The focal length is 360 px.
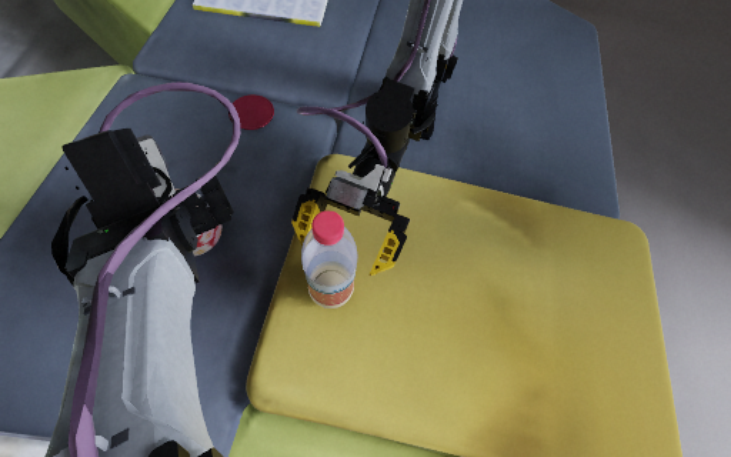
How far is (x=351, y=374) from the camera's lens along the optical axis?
506mm

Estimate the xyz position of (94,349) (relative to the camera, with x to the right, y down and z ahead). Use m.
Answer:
(-0.124, 0.055, 0.167)

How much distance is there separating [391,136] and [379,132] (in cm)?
1.7

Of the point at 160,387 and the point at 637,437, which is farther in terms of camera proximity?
the point at 637,437

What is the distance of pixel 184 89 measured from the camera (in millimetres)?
347

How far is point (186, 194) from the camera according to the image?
0.971ft

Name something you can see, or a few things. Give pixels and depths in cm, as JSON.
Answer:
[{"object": "clear water bottle", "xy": [339, 280], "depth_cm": 41.6}, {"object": "red round coaster", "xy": [257, 112], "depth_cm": 73.8}]

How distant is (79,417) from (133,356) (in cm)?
4.1

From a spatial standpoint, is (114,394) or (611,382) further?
(611,382)

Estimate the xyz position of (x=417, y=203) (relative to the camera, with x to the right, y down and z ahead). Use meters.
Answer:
(0.090, -0.043, 0.628)

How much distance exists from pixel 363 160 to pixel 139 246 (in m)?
0.307

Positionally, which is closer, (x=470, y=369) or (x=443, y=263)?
(x=470, y=369)

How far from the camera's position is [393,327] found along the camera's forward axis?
21.13 inches

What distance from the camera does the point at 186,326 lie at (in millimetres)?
240

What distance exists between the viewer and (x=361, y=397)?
0.495 m

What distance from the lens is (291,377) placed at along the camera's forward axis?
1.639 feet

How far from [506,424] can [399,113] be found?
0.434 metres

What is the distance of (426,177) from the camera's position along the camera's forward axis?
25.72 inches
